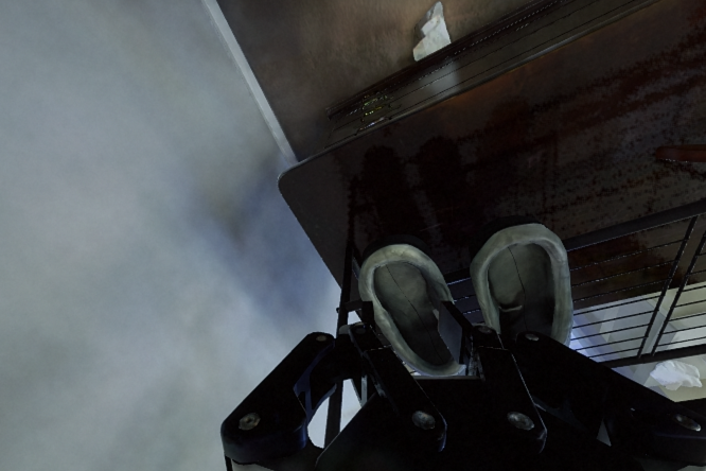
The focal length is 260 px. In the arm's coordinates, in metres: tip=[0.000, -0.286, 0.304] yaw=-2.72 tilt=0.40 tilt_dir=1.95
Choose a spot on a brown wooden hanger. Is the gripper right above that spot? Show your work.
Brown wooden hanger: at (694, 150)
Where the gripper would land: (382, 174)
Gap right in the picture ≈ 0.296 m
Gap up in the picture ≈ 0.059 m
Picture right, in the arm's axes = (cos(yaw), sin(yaw)) = (cos(-2.72), sin(-2.72)) = (-0.912, -0.409)
Picture up, in the arm's axes = (-sin(yaw), cos(yaw)) = (0.409, -0.912)
Move = gap right · picture right + gap up · picture up = 0.296 · (-0.912, -0.409) + 0.059 · (0.409, -0.912) = (-0.246, -0.175) m
Target = tip + move = (0.000, -0.286) + (-0.246, -0.175) = (-0.246, -0.461) m
Length of the move = √((-0.246)² + (-0.175)²) = 0.302 m
Lined up (within 0.02 m)? 0.302 ≥ 0.02, so no
